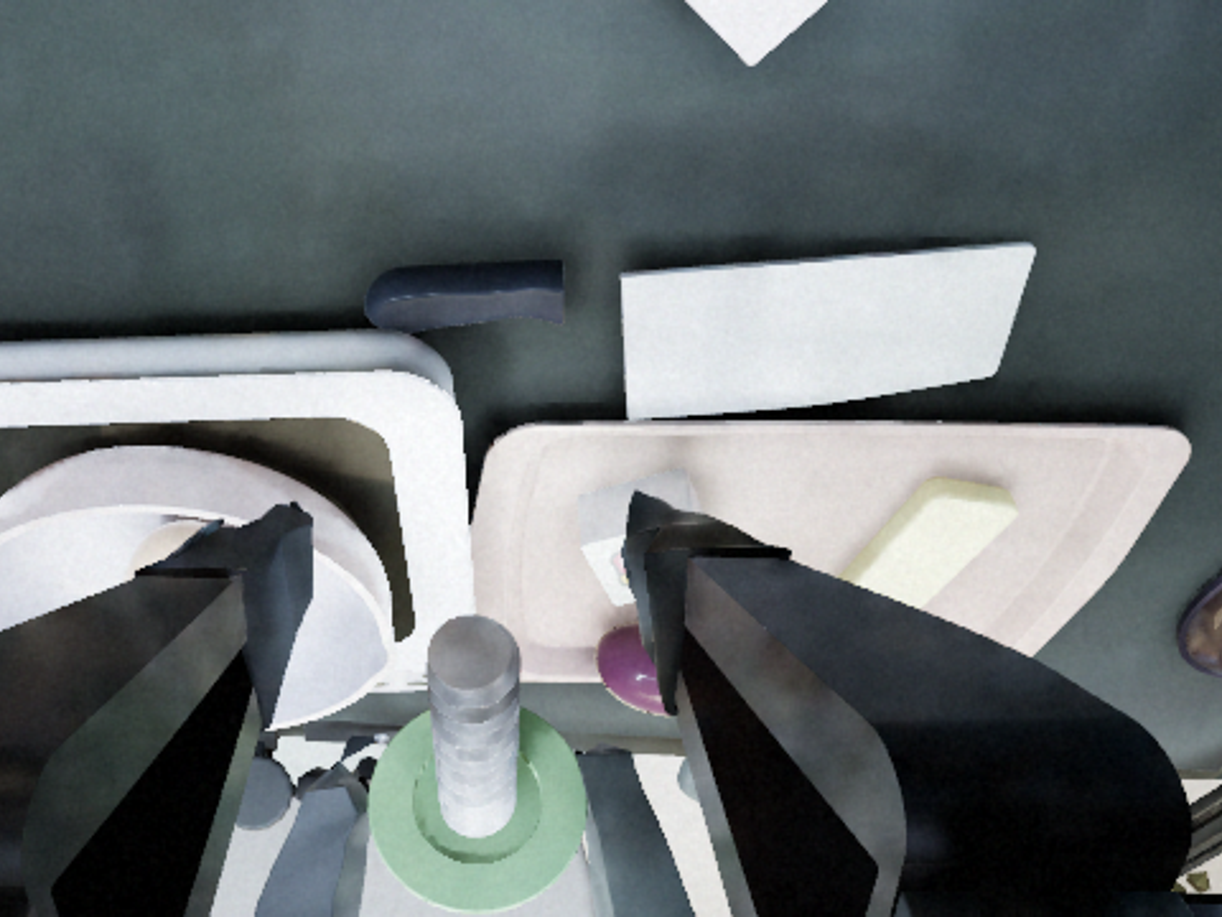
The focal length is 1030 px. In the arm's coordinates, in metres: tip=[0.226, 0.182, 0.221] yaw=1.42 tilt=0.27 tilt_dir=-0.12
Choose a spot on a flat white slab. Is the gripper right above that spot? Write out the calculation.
Flat white slab: pixel (762, 337)
Spot straight below the gripper: (467, 72)
Offset right in the image: about 0.081 m
Offset up in the image: about -0.074 m
Image right, in the arm's axes = (cos(yaw), sin(yaw)) = (cos(1.42), sin(1.42)) = (0.150, 0.989)
Image up, in the arm's axes = (-sin(yaw), cos(yaw)) = (-0.989, 0.150)
Move = offset right * image right + offset up * image up = 0.081 * (0.150, 0.989) + (-0.074) * (-0.989, 0.150) = (0.085, 0.069) m
Target = tip + move = (0.226, 0.182) + (0.085, 0.069) = (0.311, 0.251) m
Distance to move = sqrt(0.085^2 + 0.069^2) = 0.109 m
Lined up (within 0.02 m)? 0.109 >= 0.02, so no
